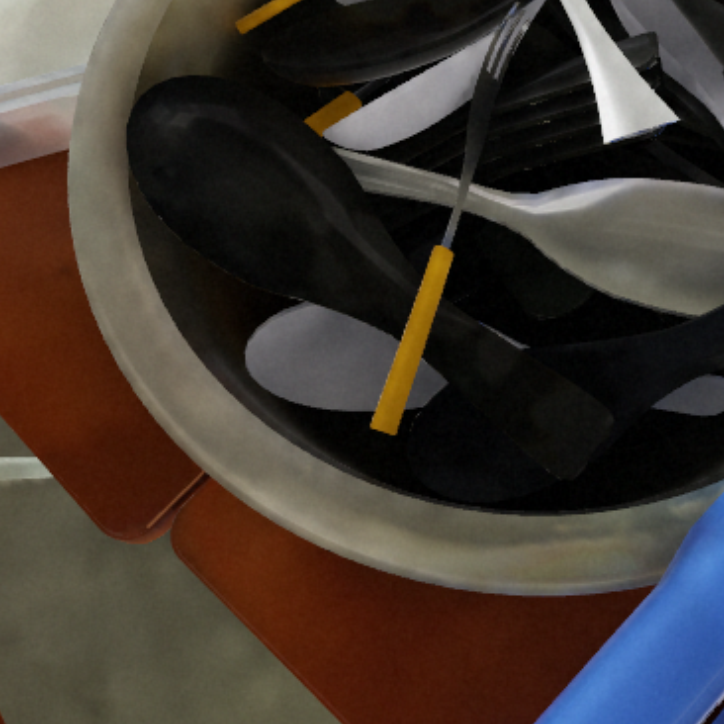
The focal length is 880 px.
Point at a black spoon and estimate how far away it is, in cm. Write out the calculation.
Pixel: (309, 222)
Edges: (233, 274), (324, 138)
Size in pixels = √((324 − 233)² + (274 − 138)²) = 164 px
Physical size ≈ 4.6 cm
Depth = focal length × physical size ÷ size in pixels = 880 × 4.6 ÷ 164 = 24.7 cm
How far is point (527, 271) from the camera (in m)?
0.281
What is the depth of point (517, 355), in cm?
24.9
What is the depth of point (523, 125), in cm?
25.9
